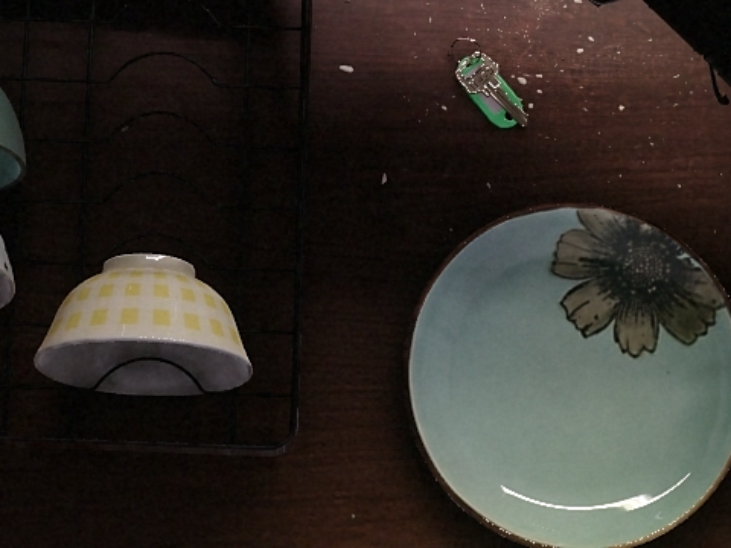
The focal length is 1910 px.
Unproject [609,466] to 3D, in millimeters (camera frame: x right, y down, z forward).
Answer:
(140, 110, 1093)

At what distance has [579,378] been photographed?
109.9cm

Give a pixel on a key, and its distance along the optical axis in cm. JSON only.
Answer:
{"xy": [494, 102], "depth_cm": 112.4}

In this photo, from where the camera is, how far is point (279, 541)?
1.076 m

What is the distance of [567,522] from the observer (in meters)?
1.080

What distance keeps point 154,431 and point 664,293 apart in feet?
1.000

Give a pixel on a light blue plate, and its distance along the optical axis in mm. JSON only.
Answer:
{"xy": [523, 417], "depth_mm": 1092}

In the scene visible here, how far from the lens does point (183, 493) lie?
1074 millimetres

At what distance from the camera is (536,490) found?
1.086 meters

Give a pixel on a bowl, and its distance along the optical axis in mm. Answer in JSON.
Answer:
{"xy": [84, 332], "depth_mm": 975}

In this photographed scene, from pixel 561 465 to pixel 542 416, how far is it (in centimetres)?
3.0

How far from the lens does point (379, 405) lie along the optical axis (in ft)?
3.586

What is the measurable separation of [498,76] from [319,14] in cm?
11.2

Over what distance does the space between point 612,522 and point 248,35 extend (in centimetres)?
34.6

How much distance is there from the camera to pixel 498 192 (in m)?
1.119

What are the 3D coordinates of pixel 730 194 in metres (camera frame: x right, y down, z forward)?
(0.216, -0.047, 1.134)

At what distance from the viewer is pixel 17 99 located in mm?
1097
